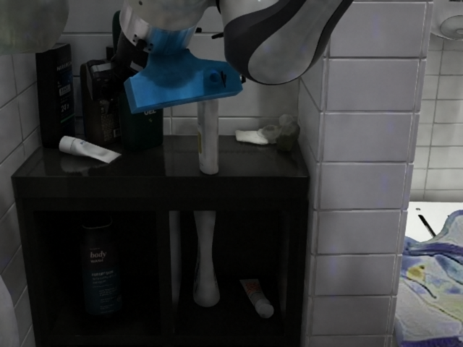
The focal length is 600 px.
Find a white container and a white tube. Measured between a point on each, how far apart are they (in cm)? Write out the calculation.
White container: at (207, 136), depth ≈ 87.4 cm
White tube: at (108, 155), depth ≈ 96.1 cm
Offset across the image ≈ 16.5 cm
Depth offset = 96.1 - 87.4 = 8.7 cm
Total distance = sqrt(offset across the image^2 + depth offset^2) = sqrt(16.5^2 + 8.7^2) = 18.7 cm
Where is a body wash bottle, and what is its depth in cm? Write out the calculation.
Position in the image: (107, 299)
Edge pixels: (81, 268), (119, 265)
Size in the image = sqrt((119 - 81)^2 + (268 - 265)^2) = 38 px
Physical size ≈ 6.2 cm
Distance from the camera = focal length * physical size / size in the image = 600 * 6.2 / 38 = 97.9 cm
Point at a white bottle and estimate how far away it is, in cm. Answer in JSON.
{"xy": [207, 298], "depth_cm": 106.0}
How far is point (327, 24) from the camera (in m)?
0.564
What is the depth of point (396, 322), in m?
1.177
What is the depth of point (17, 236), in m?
0.924
